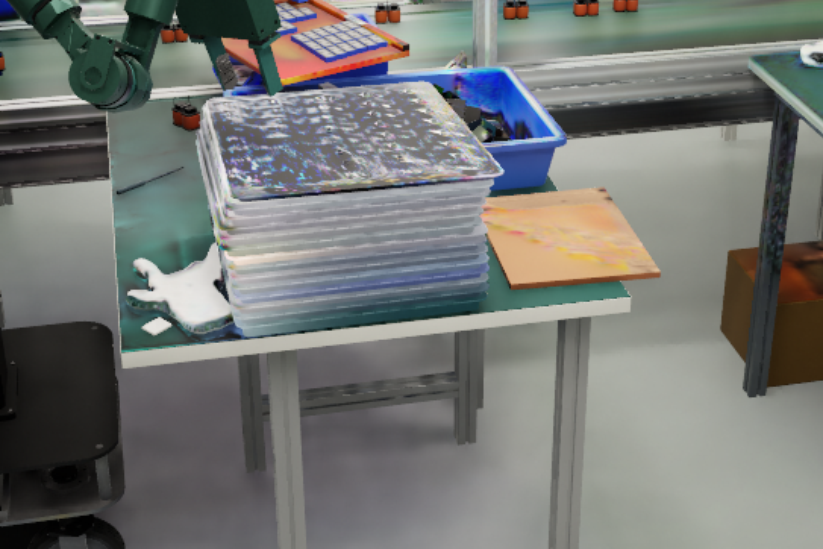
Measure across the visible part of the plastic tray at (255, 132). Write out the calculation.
Physical span: about 35.0 cm
Edge pixels: (218, 151), (468, 128)
Span in the image = sqrt((468 - 218)^2 + (151 - 128)^2) = 251 px
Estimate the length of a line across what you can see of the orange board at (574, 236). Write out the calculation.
Physical span: about 23.0 cm
Edge pixels: (489, 244), (634, 232)
Span in the image = sqrt((634 - 489)^2 + (244 - 232)^2) = 145 px
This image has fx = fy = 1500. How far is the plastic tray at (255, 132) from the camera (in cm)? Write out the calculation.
Distance = focal length * physical span / span in the image = 1500 * 35.0 / 251 = 209.2 cm
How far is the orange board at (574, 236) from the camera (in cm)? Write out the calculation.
Distance = focal length * physical span / span in the image = 1500 * 23.0 / 145 = 237.9 cm
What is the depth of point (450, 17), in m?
3.25
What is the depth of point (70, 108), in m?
2.76
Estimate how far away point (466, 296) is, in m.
2.10
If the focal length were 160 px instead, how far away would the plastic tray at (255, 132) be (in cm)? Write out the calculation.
Distance = focal length * physical span / span in the image = 160 * 35.0 / 251 = 22.3 cm
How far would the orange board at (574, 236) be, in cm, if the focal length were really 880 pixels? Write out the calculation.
Distance = focal length * physical span / span in the image = 880 * 23.0 / 145 = 139.6 cm
